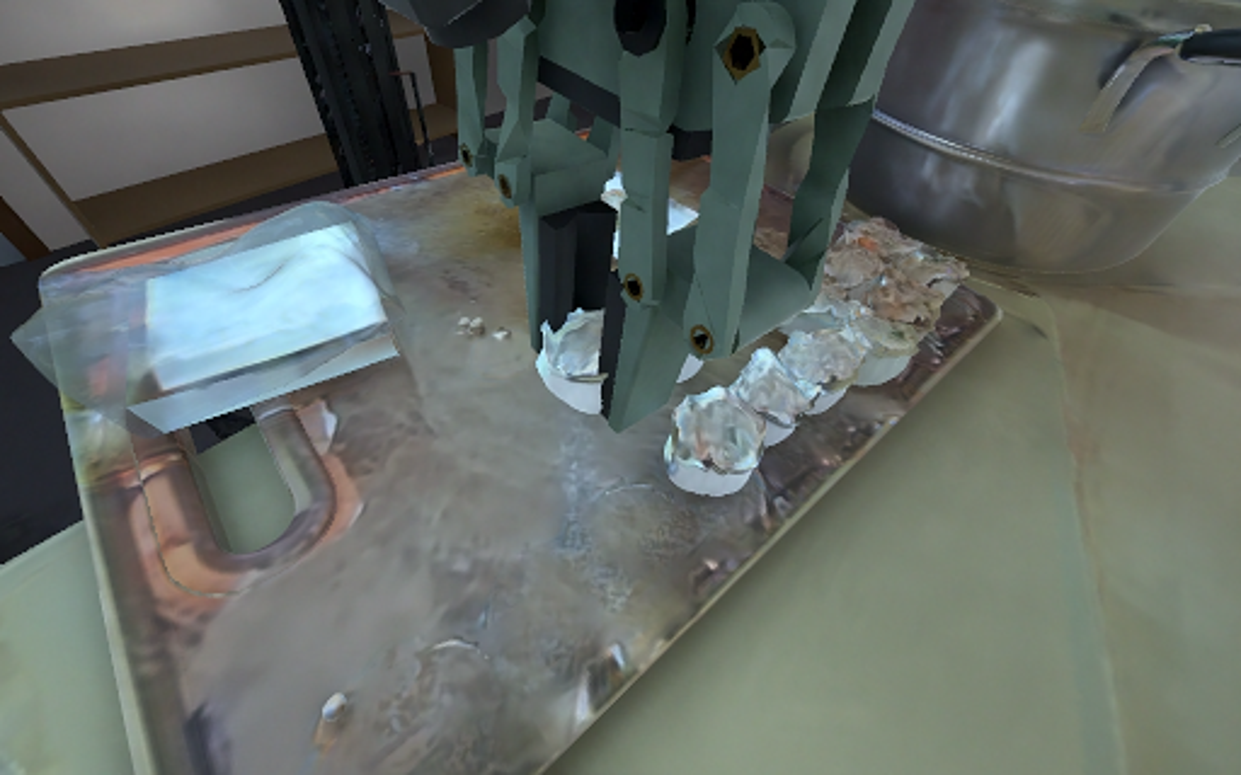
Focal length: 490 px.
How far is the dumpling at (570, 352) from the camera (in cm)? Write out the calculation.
True size ≈ 3.0 cm
Edge pixels: (567, 315), (575, 409)
Size in the image = sqrt((575 - 567)^2 + (409 - 315)^2) = 94 px
Depth = focal length * true size / size in the image = 490 * 3.0 / 94 = 15.6 cm
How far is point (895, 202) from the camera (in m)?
0.319
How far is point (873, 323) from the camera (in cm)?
21.5
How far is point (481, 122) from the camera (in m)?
0.124
